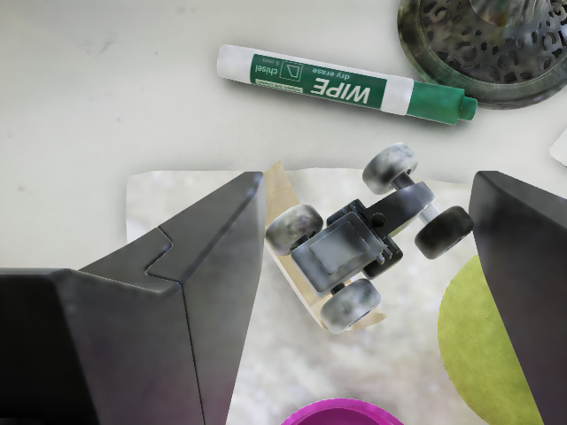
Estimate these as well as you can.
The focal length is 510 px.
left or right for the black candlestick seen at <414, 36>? right
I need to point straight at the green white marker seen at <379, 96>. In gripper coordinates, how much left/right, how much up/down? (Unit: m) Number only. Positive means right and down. (0.021, 0.020)
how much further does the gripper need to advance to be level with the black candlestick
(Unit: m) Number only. 0.168
